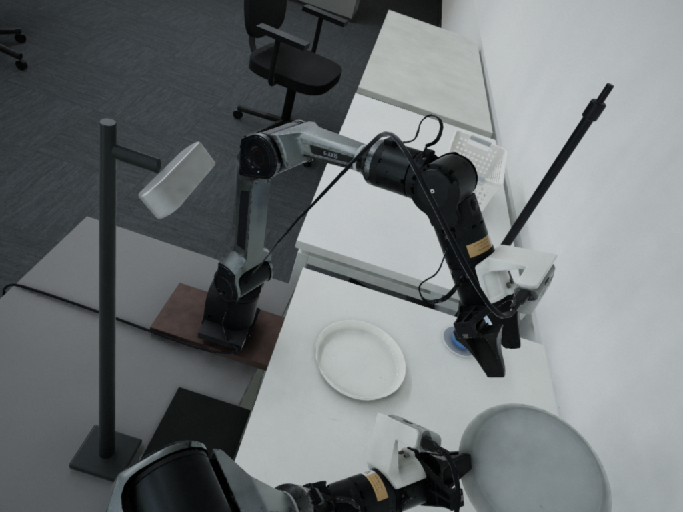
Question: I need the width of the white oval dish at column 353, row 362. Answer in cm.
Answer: It measures about 18.3 cm.

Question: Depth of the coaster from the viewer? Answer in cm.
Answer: Close to 109.2 cm.

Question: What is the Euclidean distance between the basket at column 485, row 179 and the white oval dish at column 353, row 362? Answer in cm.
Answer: My estimate is 71.8 cm.

